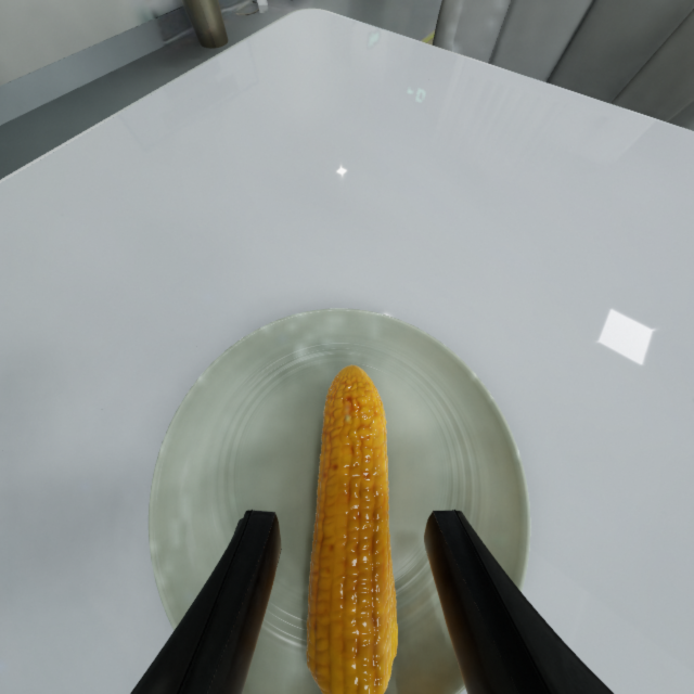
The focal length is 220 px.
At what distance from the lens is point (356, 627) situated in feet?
0.269

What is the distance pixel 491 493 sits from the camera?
0.404ft

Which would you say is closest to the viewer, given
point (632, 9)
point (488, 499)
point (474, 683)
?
point (474, 683)

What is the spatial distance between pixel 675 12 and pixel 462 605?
82.2cm

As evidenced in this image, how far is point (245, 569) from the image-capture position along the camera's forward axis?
0.075 m

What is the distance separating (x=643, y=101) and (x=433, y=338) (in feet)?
2.239

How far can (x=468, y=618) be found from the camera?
6.5 centimetres

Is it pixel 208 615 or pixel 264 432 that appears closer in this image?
pixel 208 615

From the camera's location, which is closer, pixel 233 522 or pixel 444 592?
pixel 444 592

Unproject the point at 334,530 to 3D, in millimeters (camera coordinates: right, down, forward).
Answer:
(-5, 78, 94)

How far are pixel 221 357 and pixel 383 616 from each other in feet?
0.462

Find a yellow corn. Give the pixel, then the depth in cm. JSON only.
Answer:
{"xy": [339, 604], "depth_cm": 8.5}

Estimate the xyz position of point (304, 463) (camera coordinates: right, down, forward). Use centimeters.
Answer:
(-2.7, 7.2, 13.7)

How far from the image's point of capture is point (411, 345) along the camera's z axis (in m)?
0.148

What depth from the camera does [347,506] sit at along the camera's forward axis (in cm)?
9.6

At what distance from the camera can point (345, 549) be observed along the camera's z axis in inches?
3.57

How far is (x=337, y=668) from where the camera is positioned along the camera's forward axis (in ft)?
0.260

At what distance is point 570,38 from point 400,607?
2.827ft
